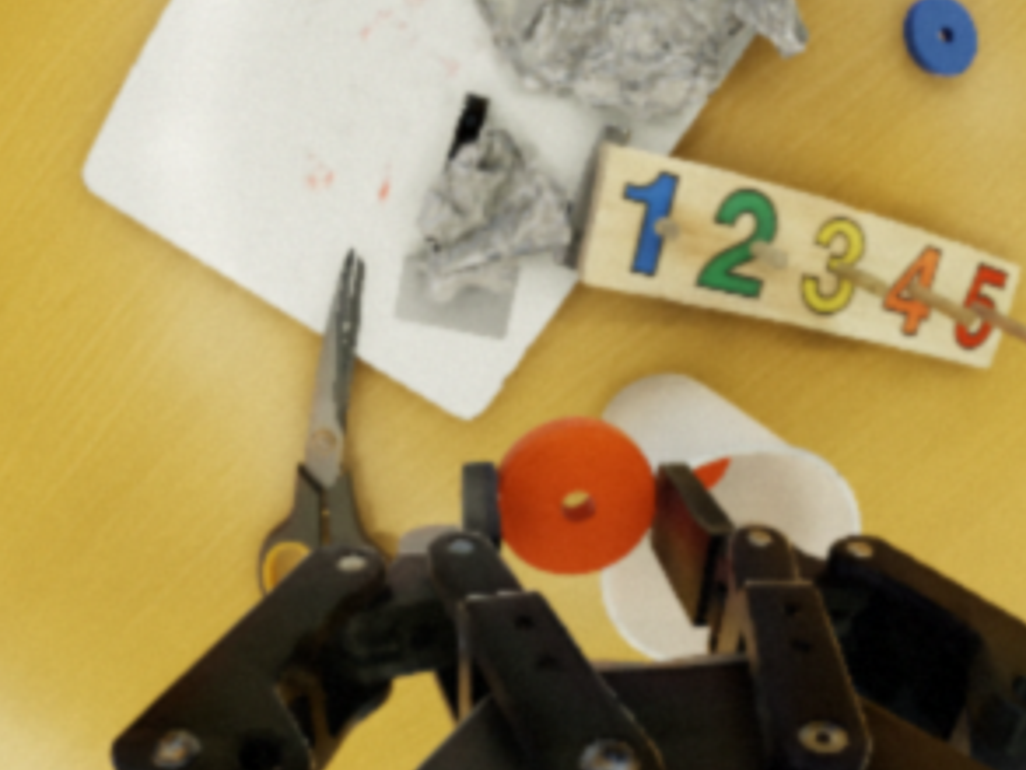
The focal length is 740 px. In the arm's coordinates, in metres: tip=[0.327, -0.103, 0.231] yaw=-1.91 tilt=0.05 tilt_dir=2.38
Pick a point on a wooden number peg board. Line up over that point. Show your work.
Wooden number peg board: pixel (887, 267)
Where the gripper would land: (527, 335)
Error right in the picture ≈ 0.151 m
Error up in the picture ≈ 0.040 m
Picture right, in the arm's axes = (cos(yaw), sin(yaw)) = (cos(-1.91), sin(-1.91)) = (-0.333, -0.943)
Picture up, in the arm's axes = (-sin(yaw), cos(yaw)) = (0.943, -0.333)
Move = error right × picture right + error up × picture up = 0.151 × (-0.333, -0.943) + 0.040 × (0.943, -0.333) = (-0.013, -0.156) m
Target = tip + move = (0.327, -0.103) + (-0.013, -0.156) = (0.314, -0.259) m
Length of the move = √((-0.013)² + (-0.156)²) = 0.157 m
Already lined up (within 0.02 m)? 0.157 ≥ 0.02, so no
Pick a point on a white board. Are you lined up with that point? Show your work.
White board: pixel (351, 71)
Where the gripper would land: (527, 335)
Error right in the picture ≈ -0.071 m
Error up in the picture ≈ 0.105 m
Picture right, in the arm's axes = (cos(yaw), sin(yaw)) = (cos(-1.91), sin(-1.91)) = (-0.333, -0.943)
Picture up, in the arm's axes = (-sin(yaw), cos(yaw)) = (0.943, -0.333)
Move = error right × picture right + error up × picture up = -0.071 × (-0.333, -0.943) + 0.105 × (0.943, -0.333) = (0.123, 0.032) m
Target = tip + move = (0.327, -0.103) + (0.123, 0.032) = (0.450, -0.071) m
Length of the move = √(0.123² + 0.032²) = 0.127 m
Lined up (within 0.02 m)? 0.127 ≥ 0.02, so no
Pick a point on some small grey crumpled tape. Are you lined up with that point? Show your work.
Small grey crumpled tape: pixel (491, 239)
Where the gripper would land: (527, 335)
Error right in the picture ≈ -0.017 m
Error up in the picture ≈ 0.042 m
Picture right, in the arm's axes = (cos(yaw), sin(yaw)) = (cos(-1.91), sin(-1.91)) = (-0.333, -0.943)
Picture up, in the arm's axes = (-sin(yaw), cos(yaw)) = (0.943, -0.333)
Move = error right × picture right + error up × picture up = -0.017 × (-0.333, -0.943) + 0.042 × (0.943, -0.333) = (0.045, 0.002) m
Target = tip + move = (0.327, -0.103) + (0.045, 0.002) = (0.372, -0.101) m
Length of the move = √(0.045² + 0.002²) = 0.045 m
Lined up (within 0.02 m)? 0.045 ≥ 0.02, so no
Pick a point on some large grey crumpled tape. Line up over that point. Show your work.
Large grey crumpled tape: pixel (607, 64)
Where the gripper would land: (527, 335)
Error right in the picture ≈ 0.025 m
Error up in the picture ≈ 0.110 m
Picture right, in the arm's axes = (cos(yaw), sin(yaw)) = (cos(-1.91), sin(-1.91)) = (-0.333, -0.943)
Picture up, in the arm's axes = (-sin(yaw), cos(yaw)) = (0.943, -0.333)
Move = error right × picture right + error up × picture up = 0.025 × (-0.333, -0.943) + 0.110 × (0.943, -0.333) = (0.095, -0.060) m
Target = tip + move = (0.327, -0.103) + (0.095, -0.060) = (0.422, -0.163) m
Length of the move = √(0.095² + (-0.060)²) = 0.112 m
Already lined up (within 0.02 m)? 0.112 ≥ 0.02, so no
